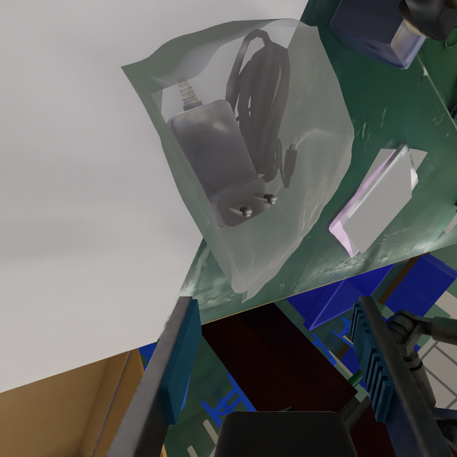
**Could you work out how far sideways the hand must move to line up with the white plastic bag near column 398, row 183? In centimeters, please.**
right 18.1

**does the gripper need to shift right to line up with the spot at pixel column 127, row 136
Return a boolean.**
false

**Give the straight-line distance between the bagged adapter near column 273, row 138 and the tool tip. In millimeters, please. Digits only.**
86

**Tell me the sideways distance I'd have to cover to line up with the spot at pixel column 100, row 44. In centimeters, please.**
left 7.3

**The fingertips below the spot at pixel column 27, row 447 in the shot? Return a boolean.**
false

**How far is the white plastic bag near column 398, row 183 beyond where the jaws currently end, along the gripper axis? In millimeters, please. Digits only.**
301

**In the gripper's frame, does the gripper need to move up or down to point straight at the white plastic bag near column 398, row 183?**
down

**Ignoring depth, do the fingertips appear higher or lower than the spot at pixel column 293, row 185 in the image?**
lower

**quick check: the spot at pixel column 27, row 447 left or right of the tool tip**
left

